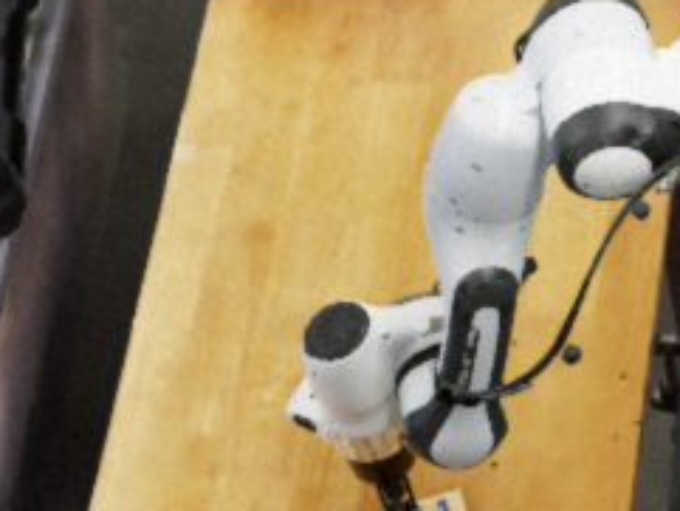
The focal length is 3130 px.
**In the actual world, the spot at 156,444 is how far from the spot at 224,153?**
0.41 m

**In the actual world, the spot at 543,422 is how far from the spot at 574,97?**
0.72 m

**In the actual world, the spot at 18,148 is how far from the spot at 396,393?**
1.18 m

**Can you tell how far the spot at 224,153 is from the camera?**
3.72 m

**how far away is the spot at 18,148 from the camera in this shot**
4.11 m

